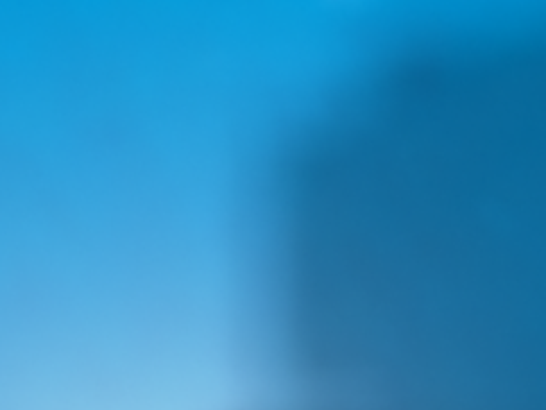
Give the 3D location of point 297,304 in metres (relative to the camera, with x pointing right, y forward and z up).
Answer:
(0.002, 0.122, -0.010)

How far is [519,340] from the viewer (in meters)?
0.120

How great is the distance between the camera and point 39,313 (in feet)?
0.407

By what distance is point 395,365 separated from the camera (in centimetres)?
12.0

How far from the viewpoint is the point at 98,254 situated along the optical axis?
0.409ft

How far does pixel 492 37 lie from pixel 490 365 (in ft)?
0.107

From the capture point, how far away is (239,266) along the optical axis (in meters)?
0.123

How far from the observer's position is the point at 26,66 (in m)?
0.129

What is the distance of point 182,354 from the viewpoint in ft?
0.401

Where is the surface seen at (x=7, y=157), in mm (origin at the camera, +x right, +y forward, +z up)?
(-26, 127, 5)

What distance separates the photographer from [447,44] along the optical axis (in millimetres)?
126

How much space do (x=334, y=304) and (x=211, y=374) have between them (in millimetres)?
14

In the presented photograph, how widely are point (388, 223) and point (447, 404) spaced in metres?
0.018

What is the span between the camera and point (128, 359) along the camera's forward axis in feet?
0.402

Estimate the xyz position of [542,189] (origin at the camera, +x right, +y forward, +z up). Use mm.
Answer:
(26, 122, 2)

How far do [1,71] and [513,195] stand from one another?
0.052 metres

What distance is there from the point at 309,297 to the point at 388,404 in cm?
1.3
